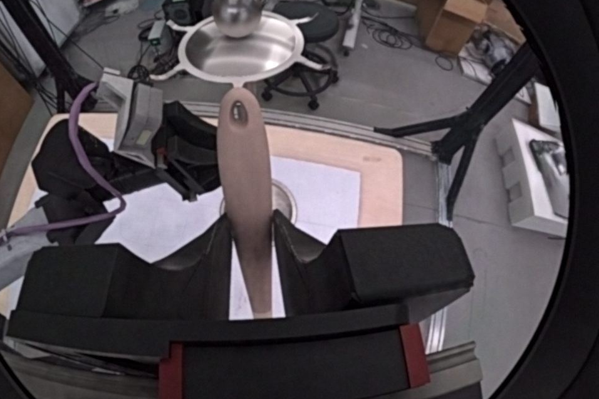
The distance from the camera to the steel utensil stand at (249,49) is 16 centimetres.
